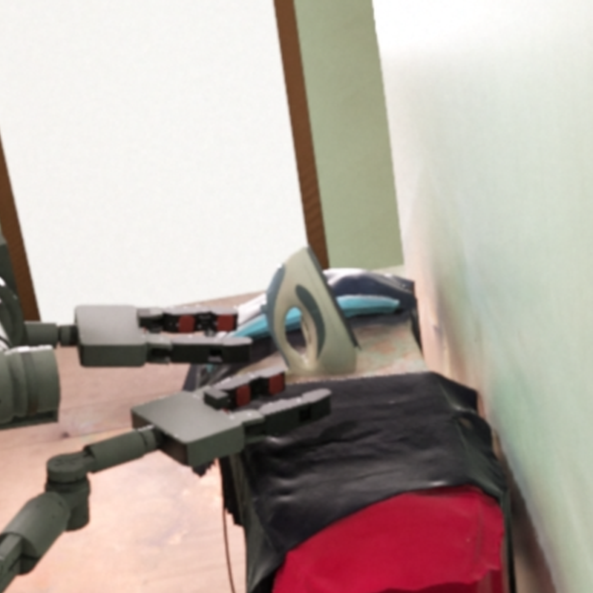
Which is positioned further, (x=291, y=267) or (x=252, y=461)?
(x=291, y=267)

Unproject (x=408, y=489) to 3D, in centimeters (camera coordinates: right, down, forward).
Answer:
(17.1, 29.6, 229.4)

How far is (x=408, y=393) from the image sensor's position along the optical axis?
102.94 inches

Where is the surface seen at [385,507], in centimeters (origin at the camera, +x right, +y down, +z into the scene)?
(13.4, 31.9, 226.1)

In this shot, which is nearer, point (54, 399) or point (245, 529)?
point (54, 399)

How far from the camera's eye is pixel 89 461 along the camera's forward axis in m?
2.313

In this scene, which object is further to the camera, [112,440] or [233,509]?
[233,509]

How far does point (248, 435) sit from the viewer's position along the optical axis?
242.9 cm

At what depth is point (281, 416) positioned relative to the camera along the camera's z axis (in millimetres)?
2442

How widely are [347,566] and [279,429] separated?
345 millimetres

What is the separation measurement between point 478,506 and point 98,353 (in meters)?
0.716

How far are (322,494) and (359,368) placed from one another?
44.0cm

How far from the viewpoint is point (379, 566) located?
2.150m

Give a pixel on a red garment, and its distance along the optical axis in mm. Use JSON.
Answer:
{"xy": [457, 586], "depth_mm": 2113}

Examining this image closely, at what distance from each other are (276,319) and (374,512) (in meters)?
0.526

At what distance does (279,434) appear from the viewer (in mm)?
2545

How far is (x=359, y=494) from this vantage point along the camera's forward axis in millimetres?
2310

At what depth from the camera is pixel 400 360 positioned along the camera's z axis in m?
2.740
